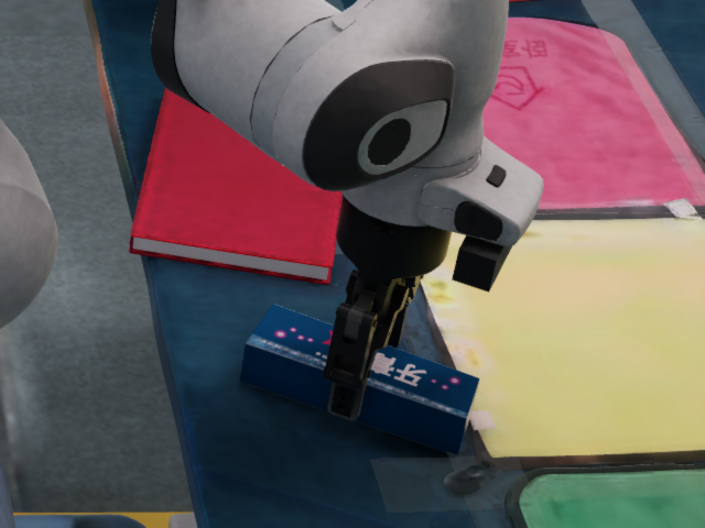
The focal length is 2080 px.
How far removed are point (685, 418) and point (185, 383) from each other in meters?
0.360

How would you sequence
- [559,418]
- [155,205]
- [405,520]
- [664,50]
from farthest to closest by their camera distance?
[664,50], [155,205], [559,418], [405,520]

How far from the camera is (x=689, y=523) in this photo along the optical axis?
1409 mm

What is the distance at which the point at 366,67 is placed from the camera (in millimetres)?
1194

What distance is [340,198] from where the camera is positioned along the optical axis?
162.9 centimetres

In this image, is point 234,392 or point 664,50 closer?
point 234,392

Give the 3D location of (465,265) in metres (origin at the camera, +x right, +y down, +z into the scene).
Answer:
(0.071, 0.001, 1.315)

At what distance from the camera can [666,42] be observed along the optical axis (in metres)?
1.943

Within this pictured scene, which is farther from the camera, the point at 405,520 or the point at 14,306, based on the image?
the point at 405,520

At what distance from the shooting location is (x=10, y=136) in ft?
3.231

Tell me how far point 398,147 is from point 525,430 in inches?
12.43

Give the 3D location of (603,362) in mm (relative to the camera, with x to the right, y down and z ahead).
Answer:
(185, 73, 1536)

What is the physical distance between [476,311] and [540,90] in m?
0.337

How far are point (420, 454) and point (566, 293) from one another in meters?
0.232

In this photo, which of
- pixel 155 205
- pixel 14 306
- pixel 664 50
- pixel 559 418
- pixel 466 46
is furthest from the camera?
pixel 664 50

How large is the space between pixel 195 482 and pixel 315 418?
0.351 feet

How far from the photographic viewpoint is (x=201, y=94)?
1.255m

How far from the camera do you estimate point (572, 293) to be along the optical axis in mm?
1599

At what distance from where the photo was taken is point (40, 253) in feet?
3.168

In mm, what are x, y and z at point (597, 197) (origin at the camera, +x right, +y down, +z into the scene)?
(202, -55, 1711)

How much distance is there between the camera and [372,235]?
52.64 inches

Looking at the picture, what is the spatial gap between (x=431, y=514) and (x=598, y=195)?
1.397 feet

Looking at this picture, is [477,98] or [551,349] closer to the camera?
[477,98]
